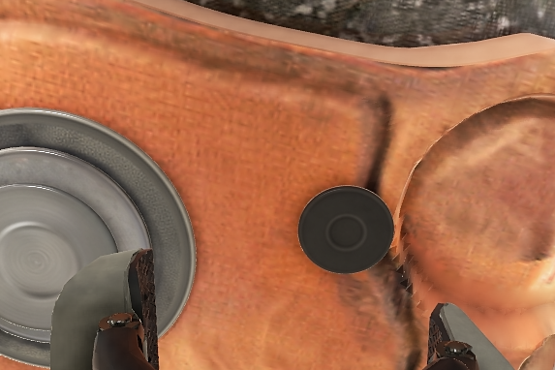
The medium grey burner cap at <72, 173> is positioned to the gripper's left.
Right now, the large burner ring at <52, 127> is 6 inches from the gripper tips.
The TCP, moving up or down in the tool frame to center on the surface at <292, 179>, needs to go 1 inch up.
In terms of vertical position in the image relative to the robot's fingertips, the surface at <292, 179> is further up.
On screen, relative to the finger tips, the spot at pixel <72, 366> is lower.
